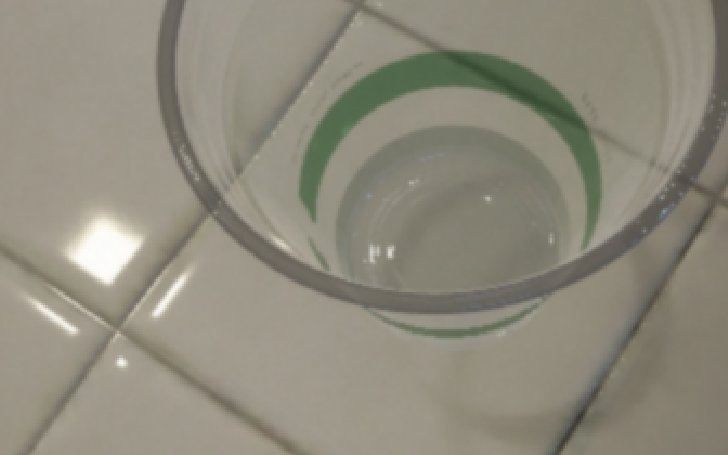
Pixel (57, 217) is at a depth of 11.9 in.
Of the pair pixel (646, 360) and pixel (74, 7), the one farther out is pixel (74, 7).
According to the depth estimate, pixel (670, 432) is 10.5 in from the camera.
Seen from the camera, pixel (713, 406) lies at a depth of 10.6 in.
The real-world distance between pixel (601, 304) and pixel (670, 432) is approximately 1.4 in.
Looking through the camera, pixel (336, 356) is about 11.1 in away.
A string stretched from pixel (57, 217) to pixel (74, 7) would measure 2.6 in.
